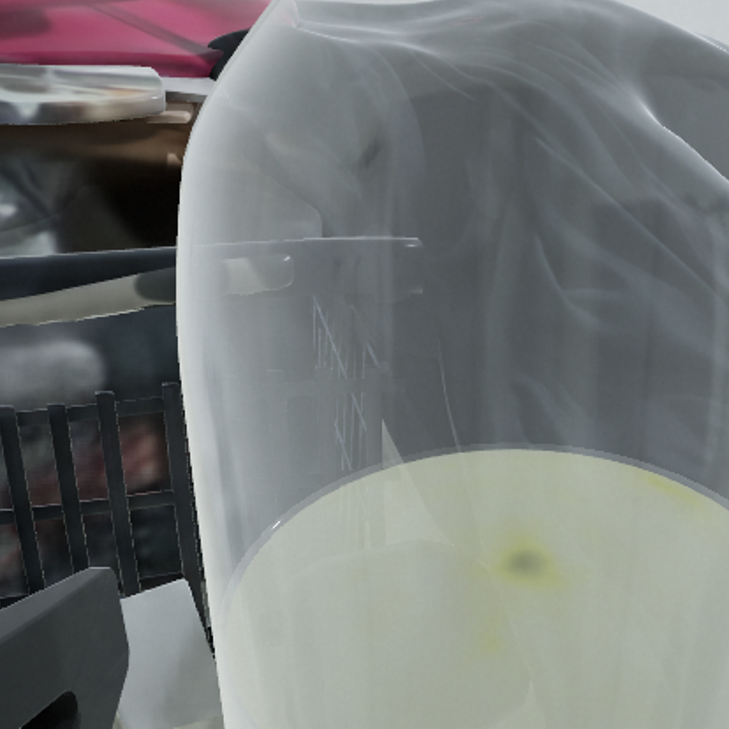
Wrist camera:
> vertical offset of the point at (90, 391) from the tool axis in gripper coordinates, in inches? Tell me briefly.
Go 2.6 inches down.
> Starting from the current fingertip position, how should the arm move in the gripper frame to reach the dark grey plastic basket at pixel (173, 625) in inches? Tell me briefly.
Head 3.8 inches left, 4.9 inches down and 5.8 inches forward.
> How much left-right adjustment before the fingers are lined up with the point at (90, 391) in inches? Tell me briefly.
5.0 inches left, roughly.
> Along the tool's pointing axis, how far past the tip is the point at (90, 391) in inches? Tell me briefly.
Approx. 7.4 inches.
